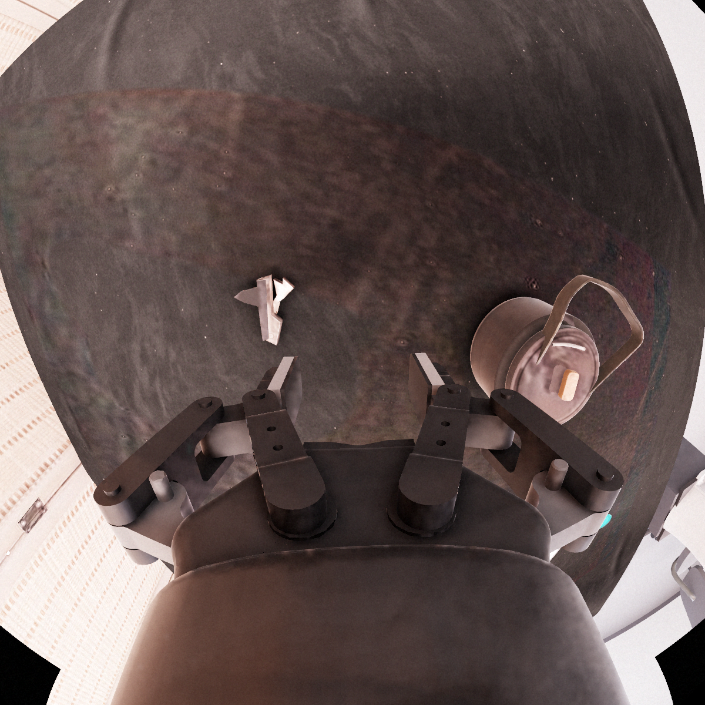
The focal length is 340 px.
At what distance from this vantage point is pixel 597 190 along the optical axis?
219 millimetres

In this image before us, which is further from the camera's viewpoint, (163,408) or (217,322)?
(163,408)

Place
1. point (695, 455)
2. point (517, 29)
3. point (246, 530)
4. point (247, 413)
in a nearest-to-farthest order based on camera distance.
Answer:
point (246, 530) < point (247, 413) < point (517, 29) < point (695, 455)

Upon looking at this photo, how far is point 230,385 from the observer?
0.916ft

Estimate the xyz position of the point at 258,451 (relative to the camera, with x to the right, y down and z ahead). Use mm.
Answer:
(-23, 24, 77)

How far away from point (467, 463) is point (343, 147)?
0.303 metres

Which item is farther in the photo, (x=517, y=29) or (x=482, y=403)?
(x=517, y=29)

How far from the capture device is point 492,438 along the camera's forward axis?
0.361ft

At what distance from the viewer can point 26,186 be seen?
0.654ft

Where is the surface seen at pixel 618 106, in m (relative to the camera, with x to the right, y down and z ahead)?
(0.252, -0.228, 0.186)

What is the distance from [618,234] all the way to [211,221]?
355mm

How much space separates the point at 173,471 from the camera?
8.2 cm

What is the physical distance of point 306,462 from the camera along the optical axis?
0.070 meters

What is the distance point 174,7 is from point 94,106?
0.115 m

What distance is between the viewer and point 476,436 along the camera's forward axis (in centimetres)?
11.2

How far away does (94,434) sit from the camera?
0.302m

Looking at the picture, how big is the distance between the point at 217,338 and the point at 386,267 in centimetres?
14.7
